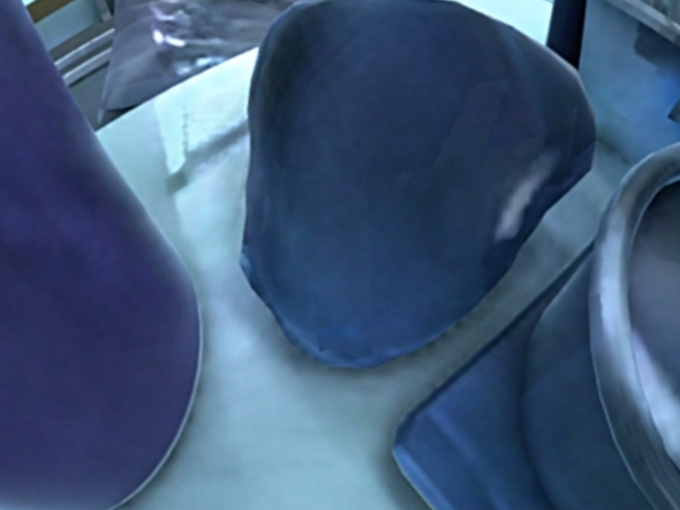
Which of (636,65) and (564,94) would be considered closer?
(564,94)

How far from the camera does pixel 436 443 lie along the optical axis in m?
0.072

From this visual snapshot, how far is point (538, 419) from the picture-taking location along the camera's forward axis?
0.205 feet

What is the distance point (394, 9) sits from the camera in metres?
0.065

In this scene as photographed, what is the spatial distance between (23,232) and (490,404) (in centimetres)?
8.4

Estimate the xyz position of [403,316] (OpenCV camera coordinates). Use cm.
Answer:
(1.2, 1.2, 8.1)

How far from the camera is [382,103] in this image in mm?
60

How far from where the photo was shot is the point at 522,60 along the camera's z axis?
2.52 inches

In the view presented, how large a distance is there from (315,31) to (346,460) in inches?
3.46

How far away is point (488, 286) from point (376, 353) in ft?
0.090

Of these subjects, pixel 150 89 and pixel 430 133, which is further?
pixel 150 89

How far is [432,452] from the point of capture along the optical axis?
71 mm

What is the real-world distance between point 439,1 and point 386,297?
0.057 m

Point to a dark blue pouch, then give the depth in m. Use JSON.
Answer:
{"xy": [382, 98], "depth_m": 0.060}

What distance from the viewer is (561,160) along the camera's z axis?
70 millimetres

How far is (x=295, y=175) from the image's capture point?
0.074 metres

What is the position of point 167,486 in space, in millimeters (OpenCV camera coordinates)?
(-43, 54, 85)

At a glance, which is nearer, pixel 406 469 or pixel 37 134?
pixel 37 134
